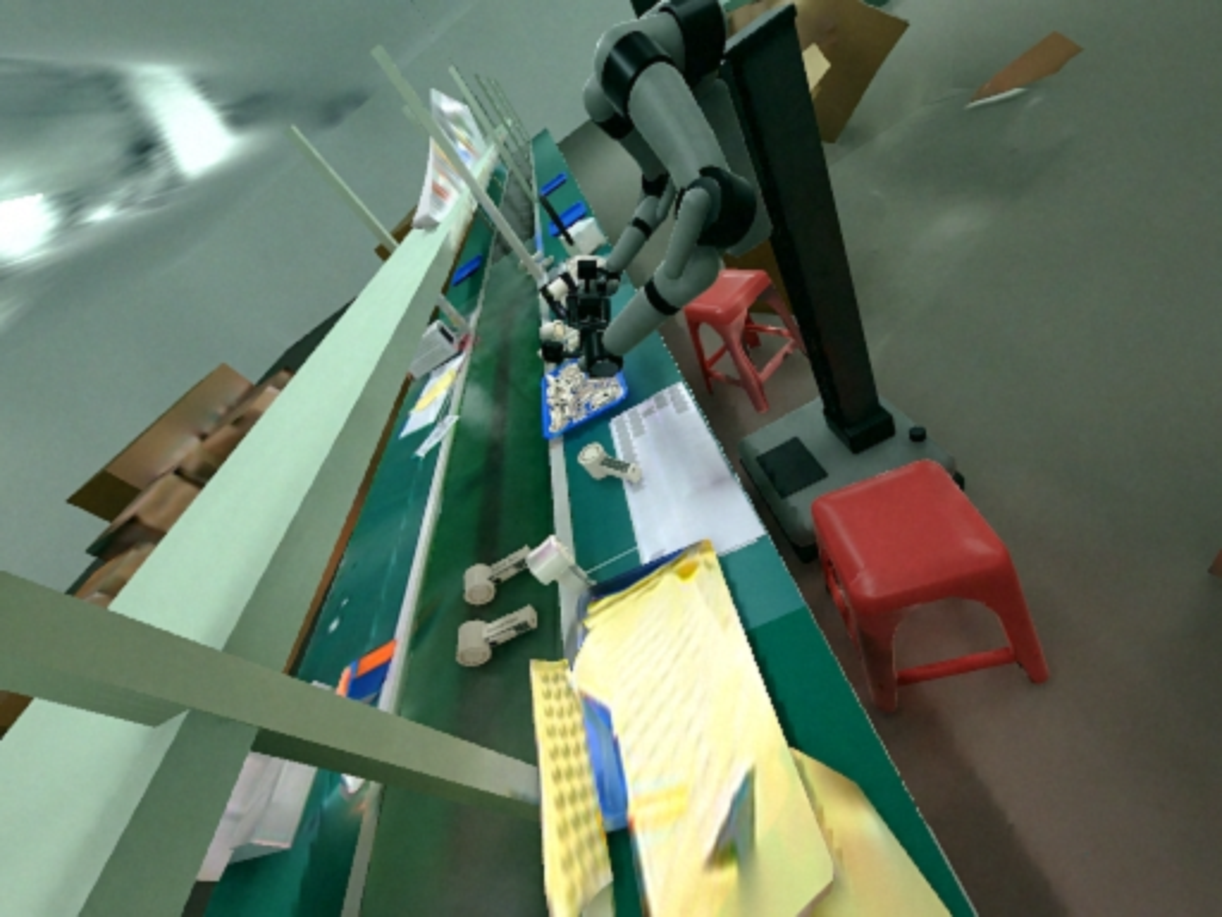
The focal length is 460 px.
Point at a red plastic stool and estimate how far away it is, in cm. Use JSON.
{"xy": [881, 531], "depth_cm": 89.1}
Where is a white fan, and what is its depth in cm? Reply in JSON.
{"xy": [478, 641], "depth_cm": 82.6}
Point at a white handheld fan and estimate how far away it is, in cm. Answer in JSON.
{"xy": [597, 469], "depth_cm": 99.9}
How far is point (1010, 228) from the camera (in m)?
1.872
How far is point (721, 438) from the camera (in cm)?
195.9
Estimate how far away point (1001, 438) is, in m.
1.356
